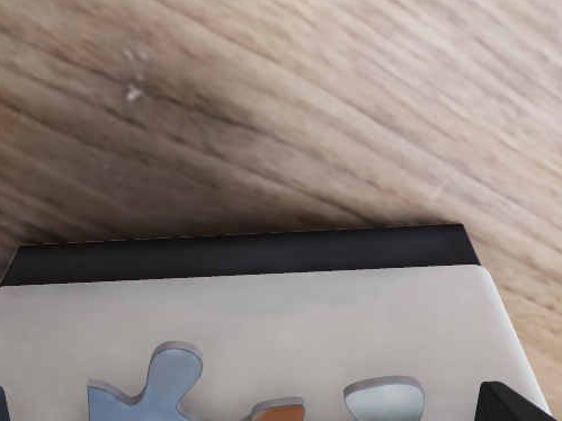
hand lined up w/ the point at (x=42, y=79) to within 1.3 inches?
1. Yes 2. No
2

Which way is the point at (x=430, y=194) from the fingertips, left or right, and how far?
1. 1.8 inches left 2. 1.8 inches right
2

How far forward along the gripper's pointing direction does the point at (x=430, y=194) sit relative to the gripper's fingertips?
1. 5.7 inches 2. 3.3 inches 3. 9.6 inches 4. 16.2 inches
2

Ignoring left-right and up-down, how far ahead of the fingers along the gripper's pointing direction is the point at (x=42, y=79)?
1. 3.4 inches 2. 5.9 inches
1

